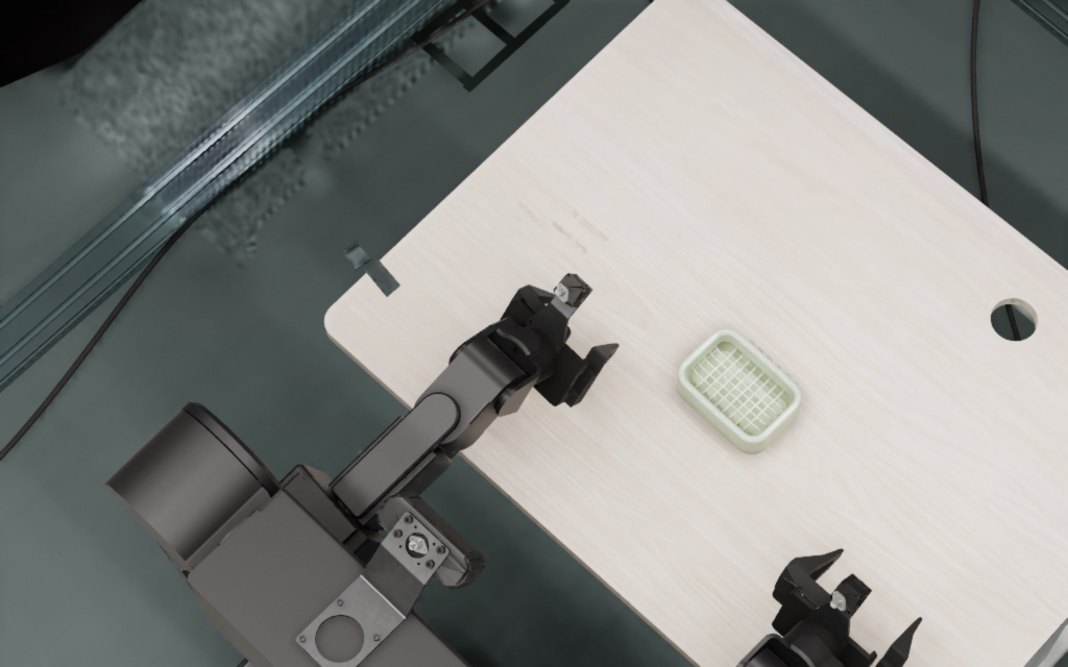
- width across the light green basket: 0.4ft
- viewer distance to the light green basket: 8.6ft
